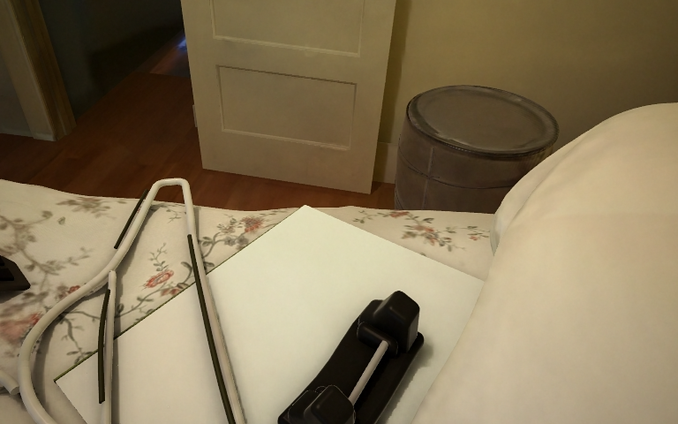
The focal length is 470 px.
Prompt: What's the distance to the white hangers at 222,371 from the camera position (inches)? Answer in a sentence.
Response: From the look of it, the white hangers at 222,371 are 13.7 inches from the camera.

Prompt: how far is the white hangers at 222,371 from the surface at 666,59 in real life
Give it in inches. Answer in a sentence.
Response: distance from the surface at 666,59 to the white hangers at 222,371 is roughly 70.4 inches

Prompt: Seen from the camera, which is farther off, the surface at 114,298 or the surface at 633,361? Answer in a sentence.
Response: Between the surface at 114,298 and the surface at 633,361, the greater distance from the camera belongs to the surface at 114,298.

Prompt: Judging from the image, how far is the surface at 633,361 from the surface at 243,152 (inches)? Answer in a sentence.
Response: The vector from the surface at 633,361 to the surface at 243,152 has a length of 69.2 inches.

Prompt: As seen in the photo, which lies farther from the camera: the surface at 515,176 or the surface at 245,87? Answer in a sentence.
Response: Depth comparison of the surface at 515,176 and the surface at 245,87: the farther is the surface at 245,87.

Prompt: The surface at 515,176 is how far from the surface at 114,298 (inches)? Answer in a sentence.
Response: From the surface at 114,298 to the surface at 515,176 it is 44.0 inches.

